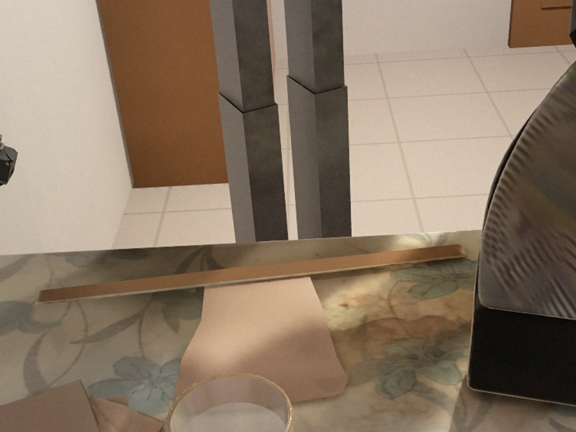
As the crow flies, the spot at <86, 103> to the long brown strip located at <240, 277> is 1.52 meters.
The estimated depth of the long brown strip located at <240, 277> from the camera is 0.83 meters.
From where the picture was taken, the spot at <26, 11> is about 1.77 meters away.
